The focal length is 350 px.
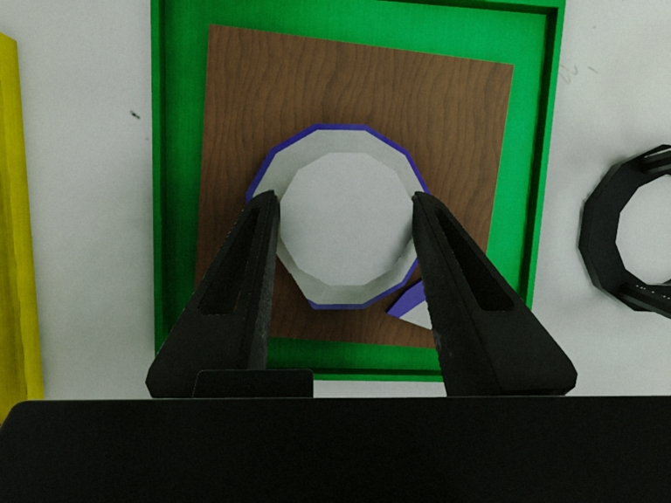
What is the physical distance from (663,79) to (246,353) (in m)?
0.256

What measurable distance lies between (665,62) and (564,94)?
0.058 m

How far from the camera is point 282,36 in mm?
168

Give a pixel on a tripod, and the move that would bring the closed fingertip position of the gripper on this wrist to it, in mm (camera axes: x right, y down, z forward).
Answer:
[600, 251], offset (142, 16, 69)

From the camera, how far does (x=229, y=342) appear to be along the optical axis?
0.071m

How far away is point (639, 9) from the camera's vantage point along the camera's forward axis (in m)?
0.186

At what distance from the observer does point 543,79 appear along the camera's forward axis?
18.1cm

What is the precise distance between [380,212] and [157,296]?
0.125m

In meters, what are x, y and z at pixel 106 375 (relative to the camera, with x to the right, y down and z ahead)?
(-0.125, 0.067, 0.192)

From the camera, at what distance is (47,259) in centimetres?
18.3

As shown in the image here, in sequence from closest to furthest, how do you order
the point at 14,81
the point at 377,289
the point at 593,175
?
1. the point at 377,289
2. the point at 14,81
3. the point at 593,175

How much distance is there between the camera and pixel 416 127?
177mm

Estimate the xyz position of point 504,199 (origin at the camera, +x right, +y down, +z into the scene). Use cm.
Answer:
(9.1, -2.8, 18.9)

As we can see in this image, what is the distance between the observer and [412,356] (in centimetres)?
19.6

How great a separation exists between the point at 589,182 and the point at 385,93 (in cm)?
12.4

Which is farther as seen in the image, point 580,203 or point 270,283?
point 580,203

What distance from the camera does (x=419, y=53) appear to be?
0.567 ft

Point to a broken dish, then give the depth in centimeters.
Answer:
[350,168], 11.5 centimeters

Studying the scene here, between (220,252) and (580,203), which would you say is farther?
(580,203)
